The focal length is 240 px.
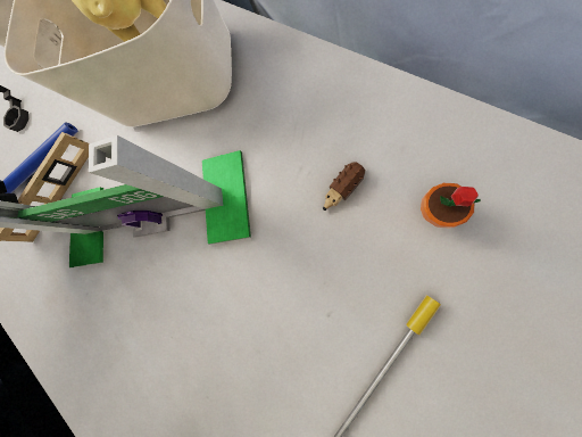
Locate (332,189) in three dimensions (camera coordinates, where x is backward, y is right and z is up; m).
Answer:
(-0.299, 0.052, 0.037)

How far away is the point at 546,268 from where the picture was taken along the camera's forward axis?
247 mm

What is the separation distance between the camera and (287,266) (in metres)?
0.316

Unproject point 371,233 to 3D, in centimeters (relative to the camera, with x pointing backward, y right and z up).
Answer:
(-29.5, 10.0, -1.9)

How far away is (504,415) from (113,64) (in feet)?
1.830

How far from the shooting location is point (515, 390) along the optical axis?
0.239m

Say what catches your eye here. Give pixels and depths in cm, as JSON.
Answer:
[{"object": "plank", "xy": [110, 200], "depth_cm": 28.5}, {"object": "purple curved bracket", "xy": [131, 217], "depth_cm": 33.6}, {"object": "tulip pot", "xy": [440, 205], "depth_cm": 24.1}, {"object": "fence", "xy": [225, 216], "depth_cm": 34.0}, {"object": "trellis", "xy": [64, 141], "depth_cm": 39.5}, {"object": "dark grey board", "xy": [160, 207], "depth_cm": 34.0}]

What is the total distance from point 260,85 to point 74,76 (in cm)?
23.1

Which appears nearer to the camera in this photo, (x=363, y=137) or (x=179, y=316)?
(x=363, y=137)

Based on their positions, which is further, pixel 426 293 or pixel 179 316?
pixel 179 316

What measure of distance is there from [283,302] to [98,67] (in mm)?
353

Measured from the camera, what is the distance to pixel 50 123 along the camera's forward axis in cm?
47.9

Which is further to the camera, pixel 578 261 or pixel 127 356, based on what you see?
pixel 127 356

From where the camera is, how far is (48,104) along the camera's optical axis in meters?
0.490

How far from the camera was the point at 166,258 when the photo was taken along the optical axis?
0.364 m

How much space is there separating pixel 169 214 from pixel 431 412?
0.414 meters

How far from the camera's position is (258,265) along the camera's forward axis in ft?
1.068

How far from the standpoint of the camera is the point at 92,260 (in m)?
0.389
